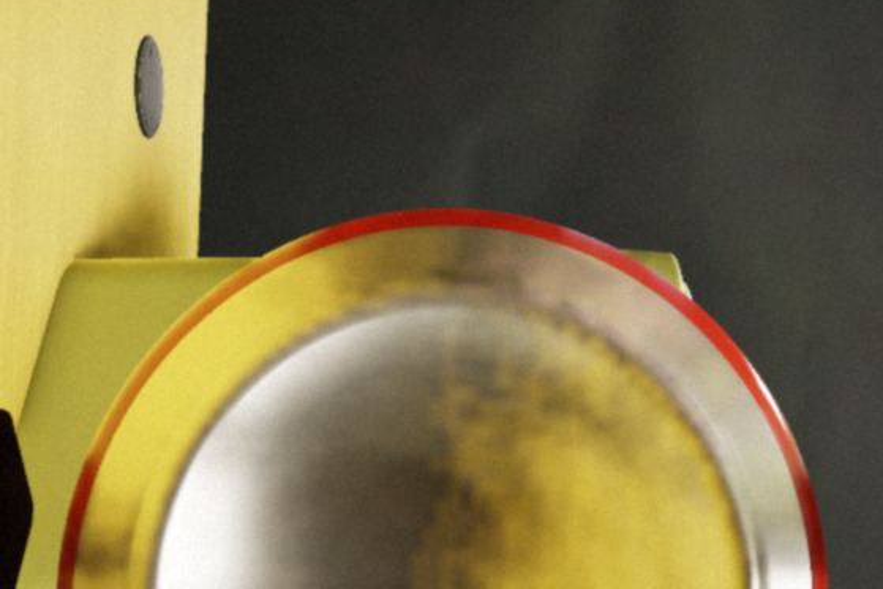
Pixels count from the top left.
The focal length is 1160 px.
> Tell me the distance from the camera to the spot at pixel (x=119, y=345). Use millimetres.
509 millimetres
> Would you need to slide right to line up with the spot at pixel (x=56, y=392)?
no
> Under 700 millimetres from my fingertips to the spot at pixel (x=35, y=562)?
yes
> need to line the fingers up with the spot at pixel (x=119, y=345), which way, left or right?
left
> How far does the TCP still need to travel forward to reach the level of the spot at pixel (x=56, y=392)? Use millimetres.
301 millimetres
